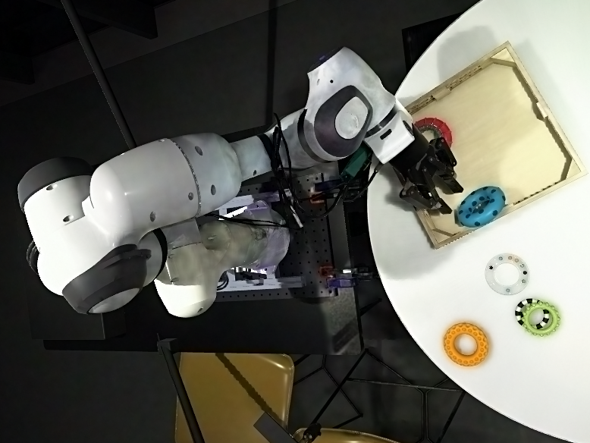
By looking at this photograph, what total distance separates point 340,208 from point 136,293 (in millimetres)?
669

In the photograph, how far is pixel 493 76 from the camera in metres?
1.02

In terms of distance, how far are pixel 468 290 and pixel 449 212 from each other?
214 millimetres

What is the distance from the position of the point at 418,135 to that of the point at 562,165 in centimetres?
31.1

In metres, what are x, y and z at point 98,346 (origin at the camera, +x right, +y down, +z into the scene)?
(-0.646, 0.409, 1.720)

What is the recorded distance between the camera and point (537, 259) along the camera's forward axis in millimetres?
997

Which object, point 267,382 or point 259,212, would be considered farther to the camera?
point 267,382

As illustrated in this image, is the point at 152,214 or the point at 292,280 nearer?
the point at 152,214

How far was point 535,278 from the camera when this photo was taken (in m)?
1.00

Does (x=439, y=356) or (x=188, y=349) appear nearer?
(x=439, y=356)

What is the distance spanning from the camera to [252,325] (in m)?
1.42

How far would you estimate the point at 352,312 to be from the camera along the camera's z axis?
126.9 cm

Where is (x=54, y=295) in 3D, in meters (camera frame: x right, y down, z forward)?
(-0.765, 0.236, 1.672)

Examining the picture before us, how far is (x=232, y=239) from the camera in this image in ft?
3.59

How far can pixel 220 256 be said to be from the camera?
1.04 m

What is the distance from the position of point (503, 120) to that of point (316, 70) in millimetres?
428

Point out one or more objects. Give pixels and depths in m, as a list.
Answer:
- dimpled ring (484, 347): 1.028 m
- blue ring (483, 215): 0.956 m
- green ring (530, 308): 0.983 m
- clear ring (522, 266): 0.989 m

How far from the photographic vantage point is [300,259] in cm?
131.5
